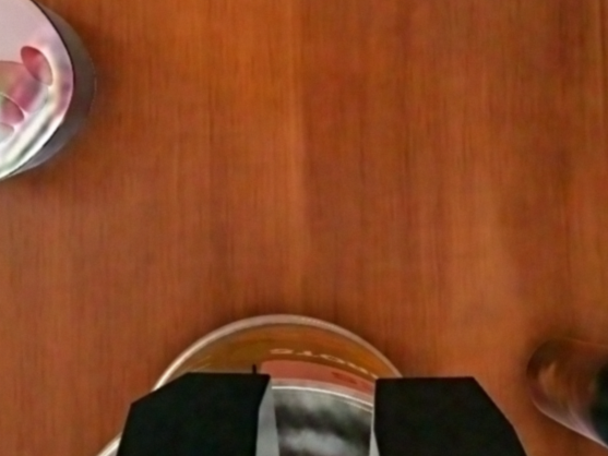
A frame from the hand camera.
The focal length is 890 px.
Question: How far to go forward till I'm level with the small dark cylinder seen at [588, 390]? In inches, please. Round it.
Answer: Approximately 1 inch.

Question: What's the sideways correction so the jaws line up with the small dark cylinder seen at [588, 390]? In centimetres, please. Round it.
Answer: Approximately 5 centimetres to the right.

